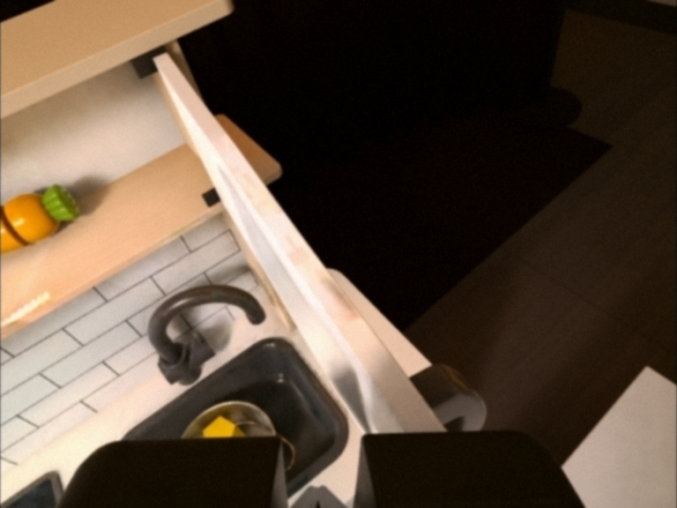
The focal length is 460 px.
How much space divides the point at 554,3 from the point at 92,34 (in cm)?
155.2

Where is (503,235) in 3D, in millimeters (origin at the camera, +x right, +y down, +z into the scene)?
(481, -55, 1341)

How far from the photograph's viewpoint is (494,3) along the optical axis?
1451 millimetres

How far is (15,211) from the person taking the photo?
0.357m

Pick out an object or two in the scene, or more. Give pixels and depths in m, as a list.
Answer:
- toy carrot (15, 228): 0.358 m
- tap spout (251, 313): 0.526 m
- microwave door (383, 390): 0.130 m

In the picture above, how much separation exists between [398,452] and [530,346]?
118.7 cm

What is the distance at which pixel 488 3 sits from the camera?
1457 millimetres

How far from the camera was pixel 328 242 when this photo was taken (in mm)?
1437

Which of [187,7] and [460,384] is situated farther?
[187,7]

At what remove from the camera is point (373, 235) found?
1.425m

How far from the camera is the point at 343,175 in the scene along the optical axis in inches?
63.91

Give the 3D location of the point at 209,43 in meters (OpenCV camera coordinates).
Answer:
(-0.321, -0.523, 1.148)

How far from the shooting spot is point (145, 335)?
1.790ft

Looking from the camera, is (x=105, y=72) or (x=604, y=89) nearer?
(x=105, y=72)

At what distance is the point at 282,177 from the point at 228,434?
1158 millimetres

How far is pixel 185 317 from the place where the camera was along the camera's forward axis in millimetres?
568

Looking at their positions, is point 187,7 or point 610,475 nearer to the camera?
point 187,7

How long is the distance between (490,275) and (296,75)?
2.710ft
